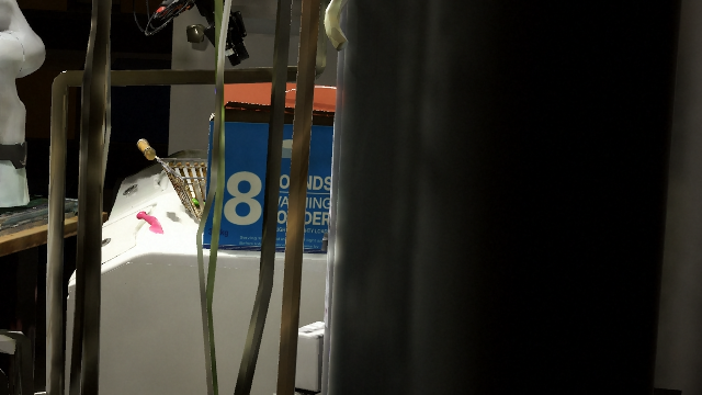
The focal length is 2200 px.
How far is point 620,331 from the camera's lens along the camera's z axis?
9.824 ft

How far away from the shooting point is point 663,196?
3.049 meters

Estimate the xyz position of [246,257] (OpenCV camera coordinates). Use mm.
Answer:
(-196, 112, 4131)

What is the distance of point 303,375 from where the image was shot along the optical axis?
3.891m

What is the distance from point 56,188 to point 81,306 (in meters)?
0.169

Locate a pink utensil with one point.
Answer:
(154, 228)

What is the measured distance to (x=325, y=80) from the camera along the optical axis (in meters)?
6.561

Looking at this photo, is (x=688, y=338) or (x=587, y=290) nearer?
(x=587, y=290)

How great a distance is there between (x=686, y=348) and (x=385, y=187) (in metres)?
0.699

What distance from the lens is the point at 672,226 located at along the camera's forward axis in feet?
11.595

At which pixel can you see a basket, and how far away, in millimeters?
[183,185], 4368 millimeters

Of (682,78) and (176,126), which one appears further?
(176,126)

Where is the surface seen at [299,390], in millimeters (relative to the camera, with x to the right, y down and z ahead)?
(-90, 342, 3912)

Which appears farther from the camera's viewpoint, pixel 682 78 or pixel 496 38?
pixel 682 78

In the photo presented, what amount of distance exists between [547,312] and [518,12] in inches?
15.79

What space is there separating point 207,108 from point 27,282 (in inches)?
67.73

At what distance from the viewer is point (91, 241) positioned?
285.0 cm

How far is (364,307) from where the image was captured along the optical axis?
302.5cm

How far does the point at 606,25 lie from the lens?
2891 millimetres
